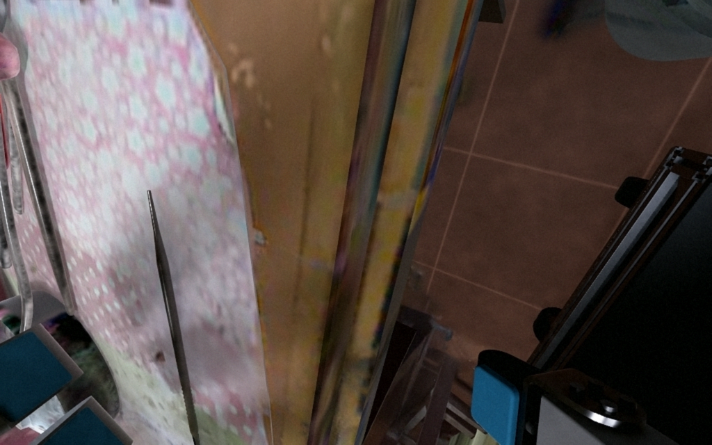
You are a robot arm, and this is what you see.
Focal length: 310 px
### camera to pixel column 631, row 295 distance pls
Its depth is about 37.0 centimeters.

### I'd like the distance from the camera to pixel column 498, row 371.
11.1 centimeters from the camera.

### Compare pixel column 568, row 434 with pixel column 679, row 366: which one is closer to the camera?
Pixel column 568, row 434, I think.

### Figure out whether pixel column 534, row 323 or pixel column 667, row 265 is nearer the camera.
That would be pixel column 667, row 265.

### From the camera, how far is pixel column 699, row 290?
About 34.0 centimeters from the camera.

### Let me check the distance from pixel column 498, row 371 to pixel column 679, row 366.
Close to 44.0 centimeters.

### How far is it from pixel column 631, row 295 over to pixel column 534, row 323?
roughly 39.6 centimeters

